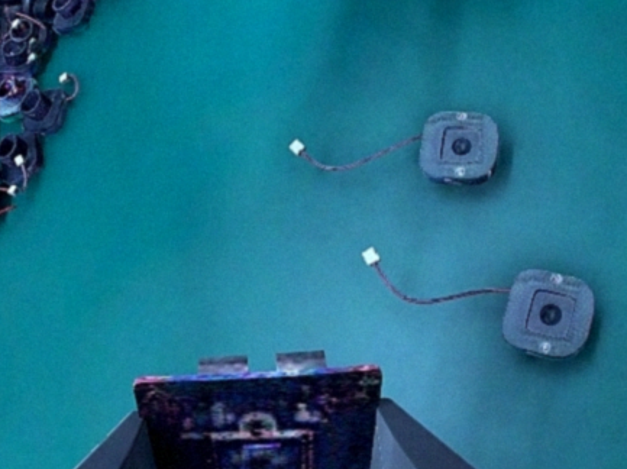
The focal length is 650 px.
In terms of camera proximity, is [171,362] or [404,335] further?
[171,362]

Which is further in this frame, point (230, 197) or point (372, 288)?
point (230, 197)

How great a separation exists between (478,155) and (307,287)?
7.3 cm

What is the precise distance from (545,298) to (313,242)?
8.4cm

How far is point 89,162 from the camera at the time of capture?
281 millimetres

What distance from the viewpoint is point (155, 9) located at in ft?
0.996

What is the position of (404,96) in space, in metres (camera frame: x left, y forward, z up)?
(-0.034, 0.237, 0.051)

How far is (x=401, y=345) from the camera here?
0.205m

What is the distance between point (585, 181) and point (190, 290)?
0.477 feet

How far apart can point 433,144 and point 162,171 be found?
0.116 metres

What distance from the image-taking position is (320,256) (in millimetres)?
226

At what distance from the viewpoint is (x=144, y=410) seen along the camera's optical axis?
0.319 feet

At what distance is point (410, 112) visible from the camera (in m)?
0.233

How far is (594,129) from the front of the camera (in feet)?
0.676

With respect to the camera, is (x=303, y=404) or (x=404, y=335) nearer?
(x=303, y=404)

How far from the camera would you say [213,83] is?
27.2 centimetres

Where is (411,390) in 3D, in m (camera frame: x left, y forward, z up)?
(-0.031, 0.199, -0.049)
